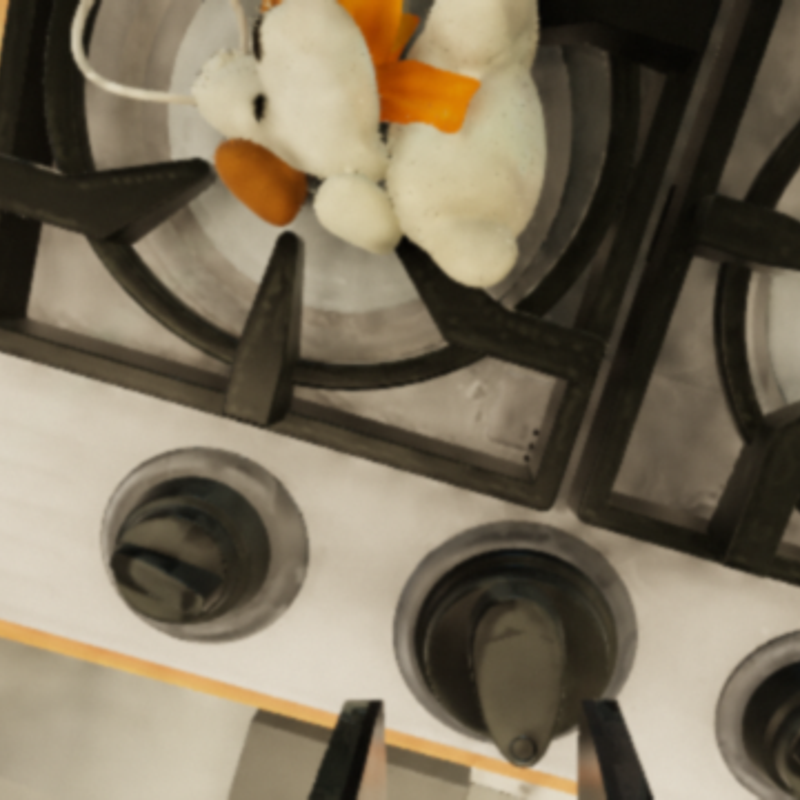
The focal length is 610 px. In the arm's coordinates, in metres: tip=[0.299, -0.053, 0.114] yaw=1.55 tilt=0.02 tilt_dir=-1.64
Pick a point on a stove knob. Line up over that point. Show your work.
Stove knob: pixel (507, 636)
Where the gripper would land: (481, 683)
Error right in the picture: about 0.006 m
Error up in the picture: about 0.010 m
Picture right, in the arm's axes = (cos(yaw), sin(yaw)) = (cos(1.55), sin(1.55)) = (0.021, 1.000)
Picture up, in the arm's axes = (-sin(yaw), cos(yaw)) = (-1.000, 0.021)
Move = error right * picture right + error up * picture up = 0.006 * (0.021, 1.000) + 0.010 * (-1.000, 0.021) = (-0.010, 0.006) m
Goal = tip + move = (0.299, -0.053) + (-0.010, 0.006) = (0.289, -0.047) m
Distance to move = sqrt((-0.010)^2 + 0.006^2) = 0.012 m
Lined up before the move (within 0.02 m)? 0.012 < 0.02, so yes
